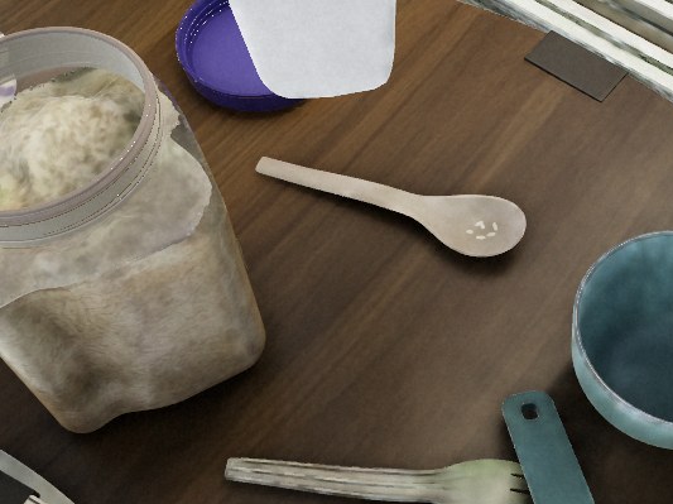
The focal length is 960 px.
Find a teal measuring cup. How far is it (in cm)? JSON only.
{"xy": [546, 486], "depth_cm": 38.9}
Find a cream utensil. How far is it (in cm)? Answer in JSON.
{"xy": [340, 479], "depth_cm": 41.3}
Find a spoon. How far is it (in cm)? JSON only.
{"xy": [495, 222], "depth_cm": 48.3}
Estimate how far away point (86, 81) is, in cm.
39.3
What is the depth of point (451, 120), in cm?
52.4
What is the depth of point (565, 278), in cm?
46.8
